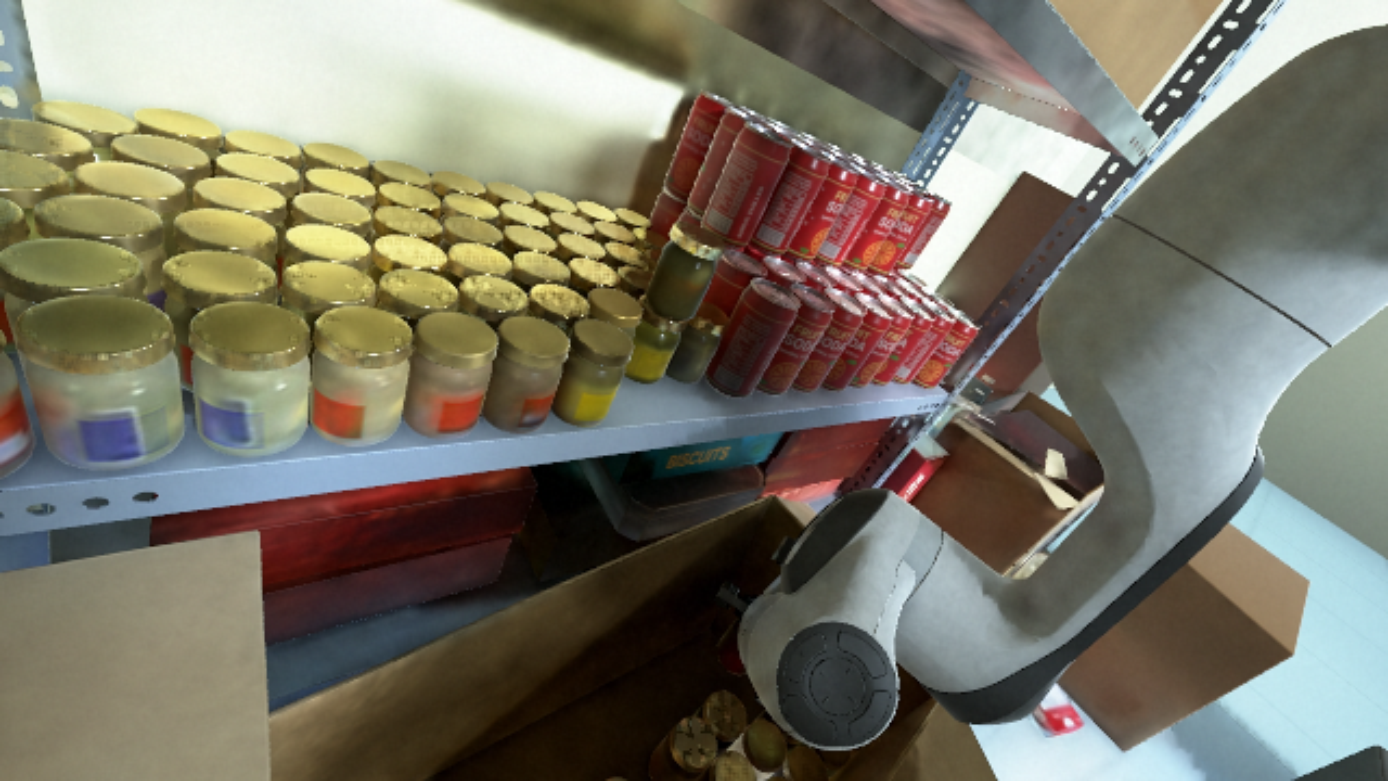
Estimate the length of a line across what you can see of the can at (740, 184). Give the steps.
Actual span ≈ 5.4 cm
Edges: (722, 175), (769, 198)
Span in the image = √((769 − 722)² + (198 − 175)²) = 52 px
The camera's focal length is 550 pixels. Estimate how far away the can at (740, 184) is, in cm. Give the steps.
Depth = focal length × actual span / span in the image = 550 × 5.4 / 52 = 57.1 cm
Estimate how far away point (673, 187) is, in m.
0.67
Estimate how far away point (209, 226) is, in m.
0.34
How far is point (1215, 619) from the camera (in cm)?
82.7
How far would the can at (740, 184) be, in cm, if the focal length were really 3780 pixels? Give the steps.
Depth = focal length × actual span / span in the image = 3780 × 5.4 / 52 = 392.5 cm
